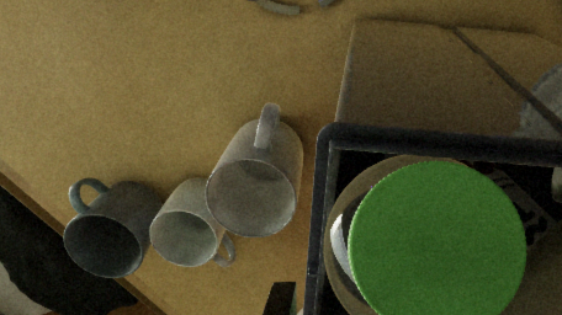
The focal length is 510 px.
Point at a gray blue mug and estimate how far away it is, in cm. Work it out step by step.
Position in the image: (133, 206)
Edges: (105, 278), (117, 182)
Size in pixels = √((117 - 105)² + (278 - 182)²) = 97 px
Physical size ≈ 11.4 cm
Distance from the camera = focal length × physical size / size in pixels = 510 × 11.4 / 97 = 59.9 cm
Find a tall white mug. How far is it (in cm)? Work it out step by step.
Position in the image: (252, 208)
Edges: (230, 231), (291, 128)
Size in pixels = √((291 - 230)² + (231 - 128)²) = 120 px
Physical size ≈ 13.2 cm
Distance from the camera = focal length × physical size / size in pixels = 510 × 13.2 / 120 = 56.1 cm
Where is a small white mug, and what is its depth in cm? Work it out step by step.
Position in the image: (185, 245)
Edges: (172, 193), (201, 265)
Size in pixels = √((201 - 172)² + (265 - 193)²) = 78 px
Physical size ≈ 8.9 cm
Distance from the camera = focal length × physical size / size in pixels = 510 × 8.9 / 78 = 58.2 cm
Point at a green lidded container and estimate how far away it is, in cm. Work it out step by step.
Position in the image: (422, 265)
Edges: (347, 249), (525, 249)
Size in pixels = 525 - 347 = 178 px
Physical size ≈ 5.8 cm
Distance from the camera = focal length × physical size / size in pixels = 510 × 5.8 / 178 = 16.6 cm
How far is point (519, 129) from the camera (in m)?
0.24
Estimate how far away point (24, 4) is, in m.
0.53
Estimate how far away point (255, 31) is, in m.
0.53
